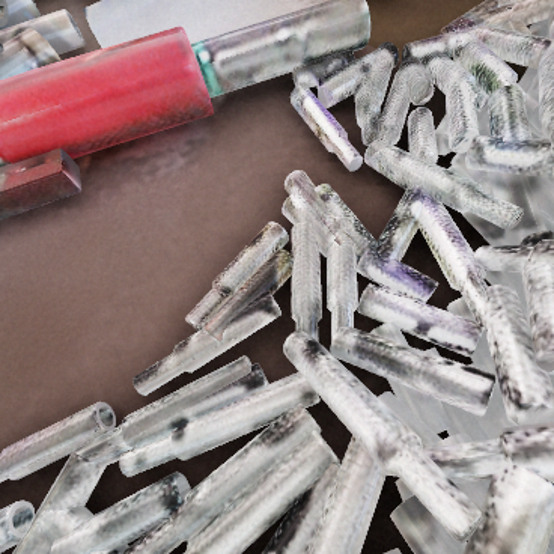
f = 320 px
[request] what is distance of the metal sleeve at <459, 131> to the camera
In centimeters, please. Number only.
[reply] 10.2
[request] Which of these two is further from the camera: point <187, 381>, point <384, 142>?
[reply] point <384, 142>
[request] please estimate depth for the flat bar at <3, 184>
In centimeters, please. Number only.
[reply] 12.9
